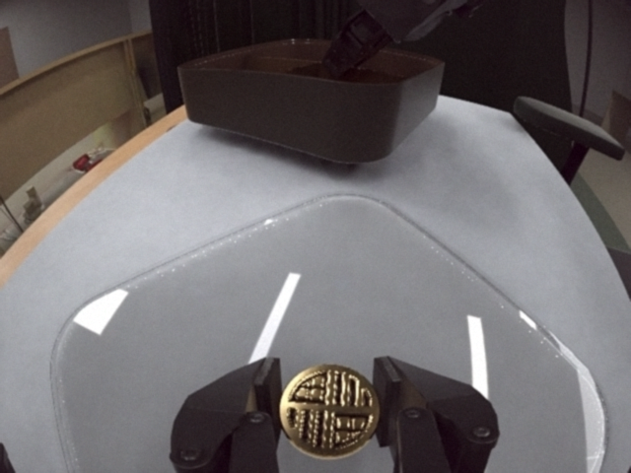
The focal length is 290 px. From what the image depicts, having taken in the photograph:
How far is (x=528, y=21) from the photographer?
916 millimetres

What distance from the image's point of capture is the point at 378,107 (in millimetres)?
193

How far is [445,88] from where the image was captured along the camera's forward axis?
4.480 feet

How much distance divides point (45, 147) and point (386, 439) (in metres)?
1.63

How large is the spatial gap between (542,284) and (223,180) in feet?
0.87

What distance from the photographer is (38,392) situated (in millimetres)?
97

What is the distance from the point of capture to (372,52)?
0.868 ft

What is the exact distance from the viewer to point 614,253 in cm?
36.5

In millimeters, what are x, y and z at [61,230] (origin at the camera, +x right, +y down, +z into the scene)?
(-230, -6, 197)

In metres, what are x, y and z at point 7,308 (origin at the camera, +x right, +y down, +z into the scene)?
(-0.237, 0.056, 0.132)

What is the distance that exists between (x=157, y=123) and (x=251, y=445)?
502 mm

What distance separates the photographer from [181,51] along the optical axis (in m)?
1.42

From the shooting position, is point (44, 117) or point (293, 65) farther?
point (44, 117)

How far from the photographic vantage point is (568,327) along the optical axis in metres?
0.13

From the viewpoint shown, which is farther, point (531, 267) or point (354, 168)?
point (354, 168)

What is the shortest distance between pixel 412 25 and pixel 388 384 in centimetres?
22.4

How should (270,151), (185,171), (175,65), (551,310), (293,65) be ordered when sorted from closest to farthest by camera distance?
1. (551,310)
2. (185,171)
3. (270,151)
4. (293,65)
5. (175,65)
